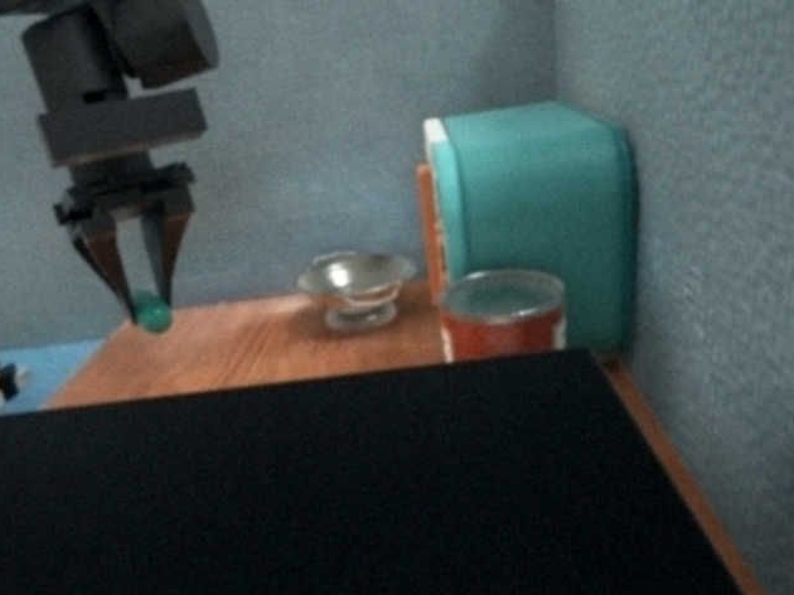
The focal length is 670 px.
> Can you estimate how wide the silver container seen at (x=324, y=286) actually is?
8.4 cm
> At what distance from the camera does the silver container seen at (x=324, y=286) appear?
59.8 cm
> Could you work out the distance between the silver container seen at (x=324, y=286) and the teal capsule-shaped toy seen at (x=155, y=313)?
15.9 cm
